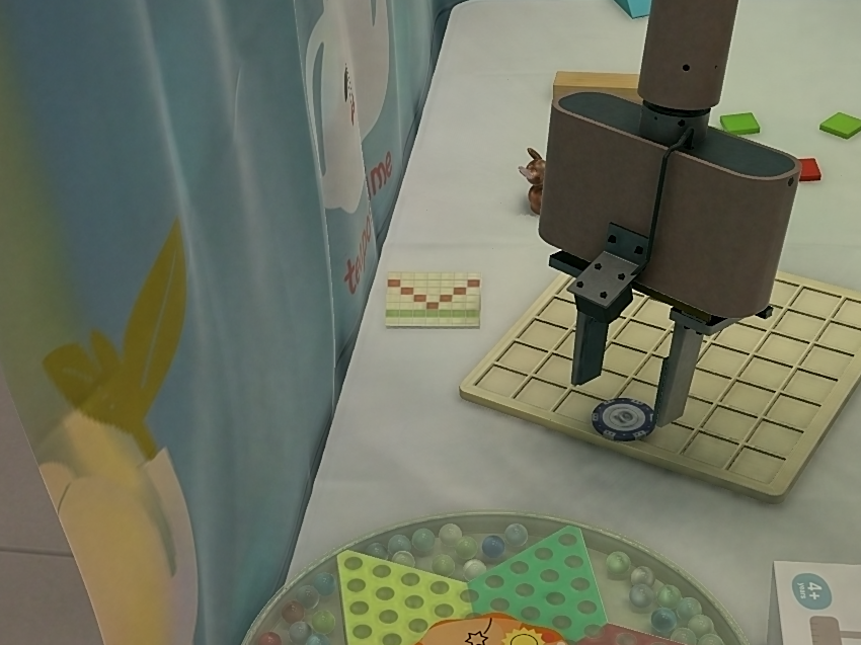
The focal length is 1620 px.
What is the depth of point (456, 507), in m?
0.985
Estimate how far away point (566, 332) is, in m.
1.098
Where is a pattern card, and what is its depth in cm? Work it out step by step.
Position in the image: (433, 301)
Opposite edges: (385, 298), (480, 298)
Size in pixels = 480 - 385 = 95 px
Physical size ~ 6.8 cm
Distance from the camera = focal length * physical size / size in pixels = 1620 * 6.8 / 95 = 116.0 cm
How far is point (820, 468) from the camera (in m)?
0.977
